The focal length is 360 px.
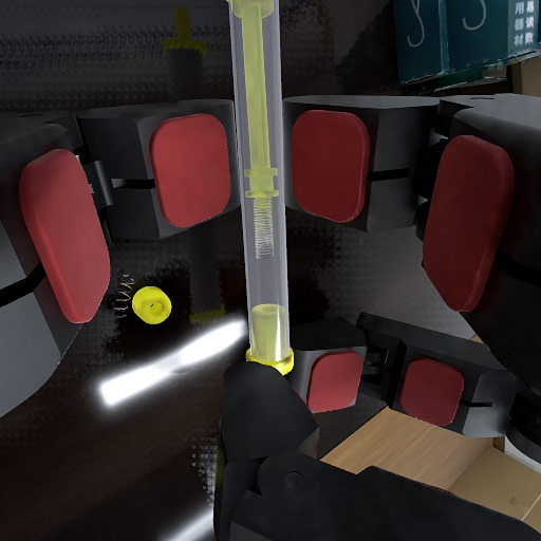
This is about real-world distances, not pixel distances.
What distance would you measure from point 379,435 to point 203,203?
175.1cm

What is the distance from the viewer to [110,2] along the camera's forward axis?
0.14m

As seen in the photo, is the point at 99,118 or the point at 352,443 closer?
the point at 99,118

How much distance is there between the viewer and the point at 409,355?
0.19 metres

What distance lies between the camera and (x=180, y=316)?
18.2 centimetres

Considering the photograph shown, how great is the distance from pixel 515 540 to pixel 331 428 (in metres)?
0.18

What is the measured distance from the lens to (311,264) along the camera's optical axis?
0.22 m

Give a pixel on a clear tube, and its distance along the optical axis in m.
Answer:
[268,203], 0.143 m

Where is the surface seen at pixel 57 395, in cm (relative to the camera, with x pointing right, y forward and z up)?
(-9.4, 15.8, -5.5)

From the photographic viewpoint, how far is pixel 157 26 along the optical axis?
15.0 centimetres

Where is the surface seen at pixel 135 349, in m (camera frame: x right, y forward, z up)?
(-0.065, 0.173, -0.038)

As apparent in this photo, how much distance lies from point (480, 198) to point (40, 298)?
0.269 ft

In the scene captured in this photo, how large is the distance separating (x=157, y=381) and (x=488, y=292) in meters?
0.16

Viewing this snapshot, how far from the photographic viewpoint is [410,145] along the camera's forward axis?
107mm

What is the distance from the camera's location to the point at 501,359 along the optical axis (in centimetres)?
6.8

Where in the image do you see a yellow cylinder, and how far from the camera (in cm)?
(142,301), 15.7 cm

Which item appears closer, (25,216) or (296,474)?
(25,216)

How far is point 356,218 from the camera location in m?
0.12

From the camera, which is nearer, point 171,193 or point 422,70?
point 171,193
